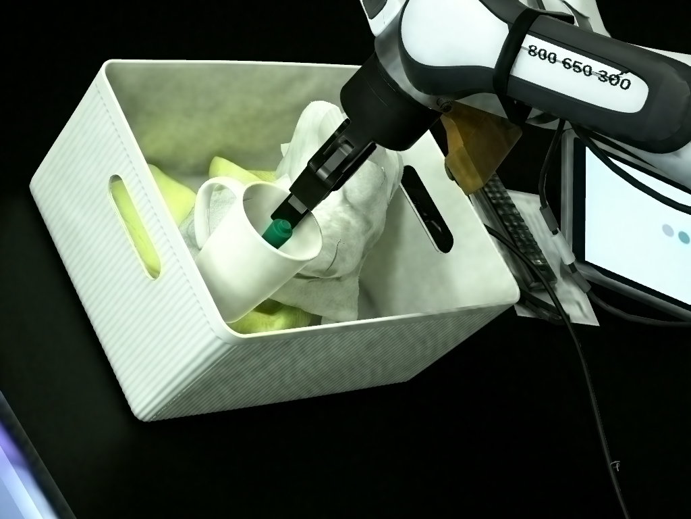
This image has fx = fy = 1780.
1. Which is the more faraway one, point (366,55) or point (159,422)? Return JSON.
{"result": "point (366,55)"}
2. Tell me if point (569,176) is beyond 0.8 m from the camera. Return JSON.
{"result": true}
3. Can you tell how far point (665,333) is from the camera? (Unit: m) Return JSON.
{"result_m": 2.13}
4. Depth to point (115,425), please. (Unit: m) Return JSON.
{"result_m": 1.53}
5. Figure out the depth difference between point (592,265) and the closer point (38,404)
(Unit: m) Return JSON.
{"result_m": 0.56}
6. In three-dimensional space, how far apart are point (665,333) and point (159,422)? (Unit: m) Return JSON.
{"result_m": 0.79}
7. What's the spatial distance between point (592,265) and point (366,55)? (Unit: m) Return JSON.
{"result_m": 0.37}
